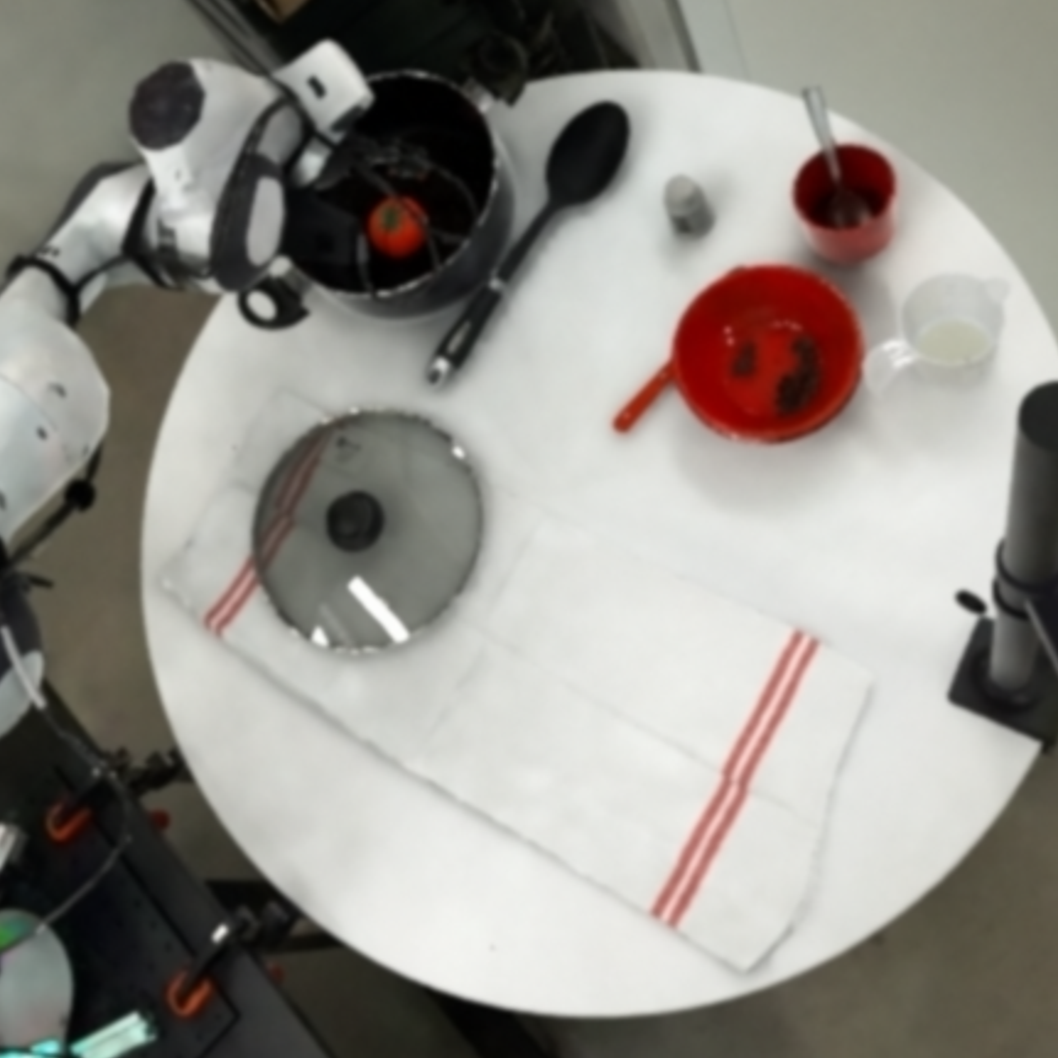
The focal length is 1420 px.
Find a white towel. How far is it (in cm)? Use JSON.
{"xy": [553, 681], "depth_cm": 129.3}
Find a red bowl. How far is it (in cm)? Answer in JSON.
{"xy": [718, 398], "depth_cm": 128.6}
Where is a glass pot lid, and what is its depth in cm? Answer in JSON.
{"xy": [335, 521], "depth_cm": 136.2}
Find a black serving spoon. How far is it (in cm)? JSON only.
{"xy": [590, 173], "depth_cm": 143.8}
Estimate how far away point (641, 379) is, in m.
1.351
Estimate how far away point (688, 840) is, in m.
1.199
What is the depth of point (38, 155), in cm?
237.4
